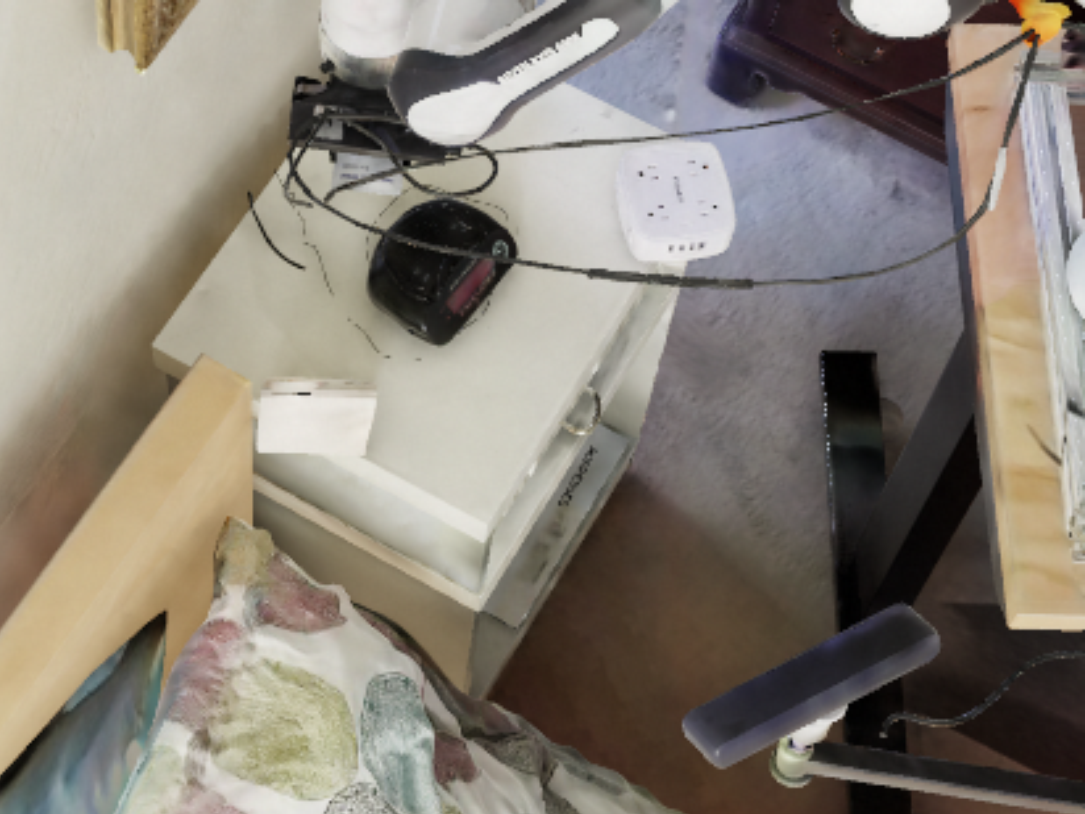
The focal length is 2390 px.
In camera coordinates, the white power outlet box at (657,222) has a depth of 2.25 meters.
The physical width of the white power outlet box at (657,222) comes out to 0.11 meters.
